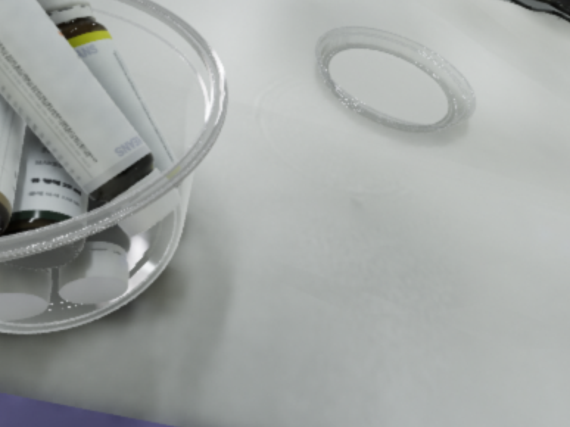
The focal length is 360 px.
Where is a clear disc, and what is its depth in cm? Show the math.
Location: (395, 69)
Edges: (316, 43), (468, 119)
Apparent size = sqrt((468 - 316)^2 + (119 - 43)^2) = 170 px
Real size: about 12.2 cm
Distance from the camera = focal length * real size / apparent size = 360 * 12.2 / 170 = 25.8 cm
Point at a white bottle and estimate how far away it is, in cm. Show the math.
Location: (58, 83)
Edges: (16, 111), (80, 59)
Apparent size = sqrt((80 - 16)^2 + (111 - 59)^2) = 82 px
Real size: about 2.3 cm
Distance from the camera = focal length * real size / apparent size = 360 * 2.3 / 82 = 10.1 cm
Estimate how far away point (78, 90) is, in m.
0.102
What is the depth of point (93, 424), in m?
0.108
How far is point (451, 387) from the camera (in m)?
0.140
